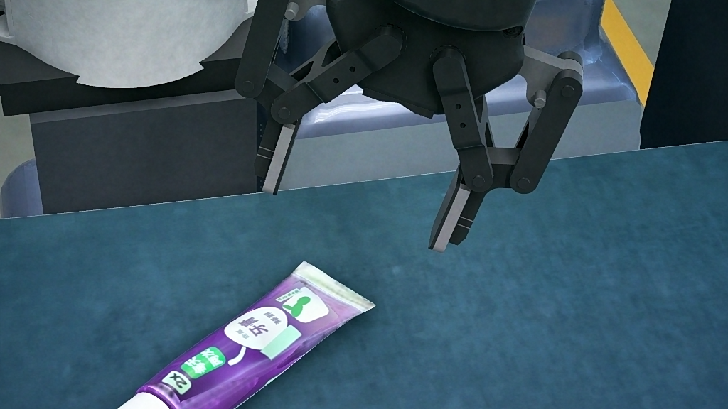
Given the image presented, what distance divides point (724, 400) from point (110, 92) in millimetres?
408

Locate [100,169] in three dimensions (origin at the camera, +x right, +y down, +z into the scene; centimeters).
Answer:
(-16.8, -2.2, 89.5)

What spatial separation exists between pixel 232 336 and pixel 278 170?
0.13m

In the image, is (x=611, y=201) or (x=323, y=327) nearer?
(x=323, y=327)

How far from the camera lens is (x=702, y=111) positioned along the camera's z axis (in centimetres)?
108.1

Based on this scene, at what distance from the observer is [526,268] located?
78.8 cm

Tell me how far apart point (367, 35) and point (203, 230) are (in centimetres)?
25.7

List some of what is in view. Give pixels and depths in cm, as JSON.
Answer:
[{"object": "purple toothpaste tube", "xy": [229, 361], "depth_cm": 69.1}]

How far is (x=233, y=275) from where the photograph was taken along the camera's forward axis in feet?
2.53

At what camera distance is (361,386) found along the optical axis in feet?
2.36

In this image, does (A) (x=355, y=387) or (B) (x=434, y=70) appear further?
(A) (x=355, y=387)

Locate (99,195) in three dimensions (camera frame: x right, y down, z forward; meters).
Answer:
(-0.172, -0.006, 0.910)

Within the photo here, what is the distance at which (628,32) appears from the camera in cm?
220.6

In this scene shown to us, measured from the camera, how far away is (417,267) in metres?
0.78

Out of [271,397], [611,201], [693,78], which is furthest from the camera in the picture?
[693,78]

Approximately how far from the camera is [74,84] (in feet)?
2.81

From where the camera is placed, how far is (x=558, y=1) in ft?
3.15

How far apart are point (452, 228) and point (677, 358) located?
0.640 feet
